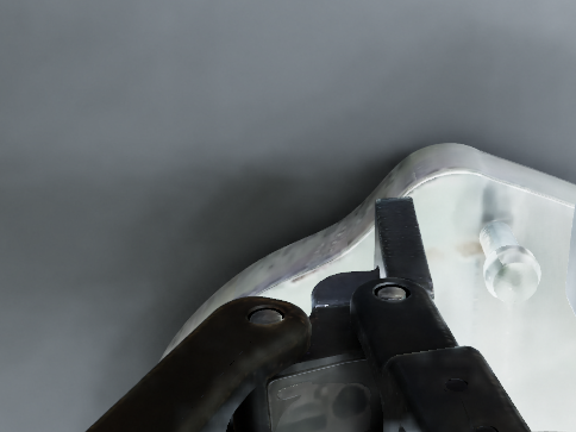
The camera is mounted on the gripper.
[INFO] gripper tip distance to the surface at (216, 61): 77 millimeters.
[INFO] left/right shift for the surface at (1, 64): Left: 106 millimeters.
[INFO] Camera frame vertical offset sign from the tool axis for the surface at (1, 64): Up.
